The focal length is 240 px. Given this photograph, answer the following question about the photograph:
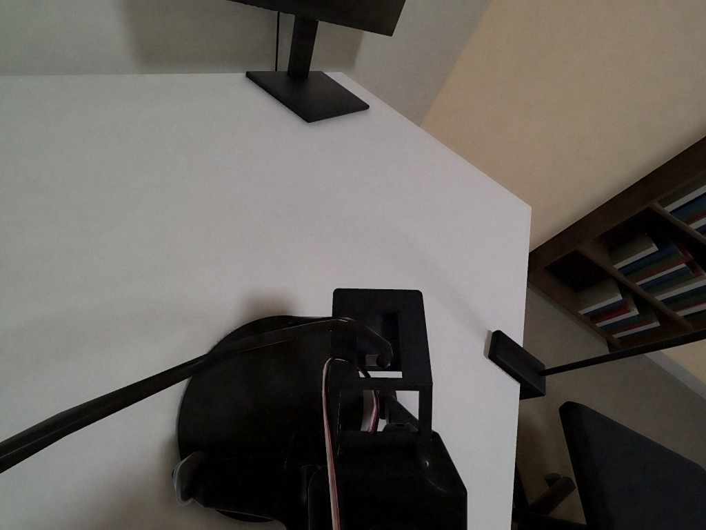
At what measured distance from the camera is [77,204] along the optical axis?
19.4 cm

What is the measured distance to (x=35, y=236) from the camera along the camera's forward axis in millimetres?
171

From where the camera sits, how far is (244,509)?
0.107m

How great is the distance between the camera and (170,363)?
15.8cm

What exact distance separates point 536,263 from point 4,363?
2126mm

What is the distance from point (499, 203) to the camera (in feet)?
1.720

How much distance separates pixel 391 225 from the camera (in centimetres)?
33.3

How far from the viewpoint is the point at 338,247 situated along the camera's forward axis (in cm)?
27.2

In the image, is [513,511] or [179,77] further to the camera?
[513,511]

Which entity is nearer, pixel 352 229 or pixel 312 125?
pixel 352 229

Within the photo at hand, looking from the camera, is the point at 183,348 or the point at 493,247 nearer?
the point at 183,348

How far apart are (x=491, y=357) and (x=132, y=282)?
0.332 meters

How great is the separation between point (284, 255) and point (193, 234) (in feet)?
0.267

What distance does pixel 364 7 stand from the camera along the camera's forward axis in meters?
0.452

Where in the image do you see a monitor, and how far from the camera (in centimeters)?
(309, 99), 44.7 centimeters

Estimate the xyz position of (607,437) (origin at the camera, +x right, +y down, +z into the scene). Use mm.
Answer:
(625, 422, 586)

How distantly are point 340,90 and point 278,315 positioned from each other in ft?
1.791

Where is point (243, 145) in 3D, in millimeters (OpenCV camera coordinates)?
(-144, -158, 315)
